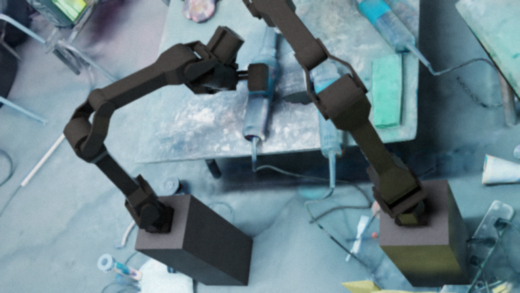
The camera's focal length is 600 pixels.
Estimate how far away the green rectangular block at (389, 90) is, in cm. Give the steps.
Actual span ≈ 7.2 cm
Edges: (371, 90), (403, 90)
Span in pixels = 403 − 371 = 32 px
Depth = focal length × actual span ÷ span in pixels = 600 × 7.2 ÷ 32 = 135.0 cm
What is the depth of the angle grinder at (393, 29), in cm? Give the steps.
Actual span ≈ 5.8 cm
Edges: (383, 39), (403, 22)
Span in pixels = √((403 − 383)² + (39 − 22)²) = 26 px
Depth = focal length × actual span ÷ span in pixels = 600 × 5.8 ÷ 26 = 133.8 cm
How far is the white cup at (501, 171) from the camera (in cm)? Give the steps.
Actual span ≈ 6.1 cm
Edges: (501, 158), (501, 182)
Span in pixels = 182 − 158 = 24 px
Depth = focal length × actual span ÷ span in pixels = 600 × 6.1 ÷ 24 = 152.5 cm
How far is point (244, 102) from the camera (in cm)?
155.7
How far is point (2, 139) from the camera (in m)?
2.483
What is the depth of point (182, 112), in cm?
162.3
